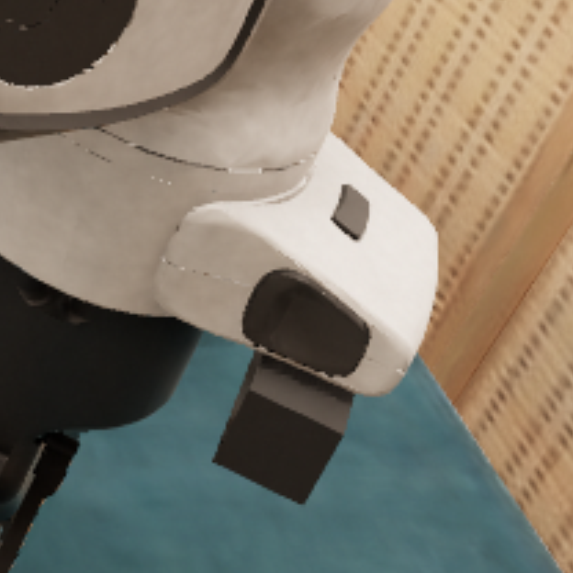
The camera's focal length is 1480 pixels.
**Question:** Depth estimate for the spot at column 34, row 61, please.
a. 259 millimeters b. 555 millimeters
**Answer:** a. 259 millimeters

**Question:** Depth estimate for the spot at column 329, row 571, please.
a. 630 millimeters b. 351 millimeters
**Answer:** a. 630 millimeters

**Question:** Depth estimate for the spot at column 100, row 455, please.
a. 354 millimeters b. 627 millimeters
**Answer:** b. 627 millimeters

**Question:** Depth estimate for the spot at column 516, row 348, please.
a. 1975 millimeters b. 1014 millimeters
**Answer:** b. 1014 millimeters

